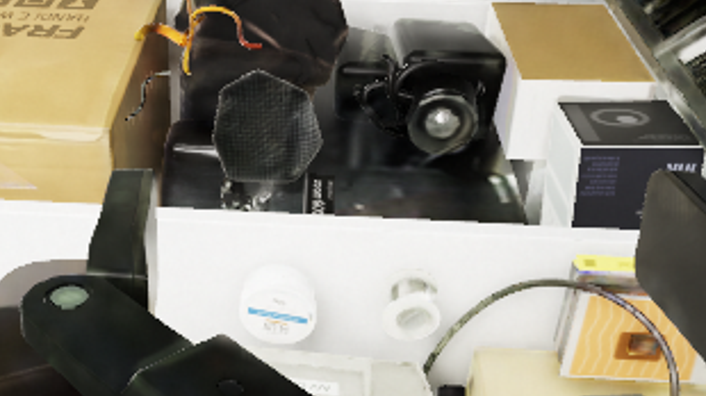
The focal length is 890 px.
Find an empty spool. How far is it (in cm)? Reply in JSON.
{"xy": [413, 322], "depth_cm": 67.5}
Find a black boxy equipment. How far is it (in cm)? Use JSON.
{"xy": [408, 76], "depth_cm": 90.4}
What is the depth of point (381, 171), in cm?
89.6
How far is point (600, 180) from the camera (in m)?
0.794
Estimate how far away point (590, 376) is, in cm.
67.4
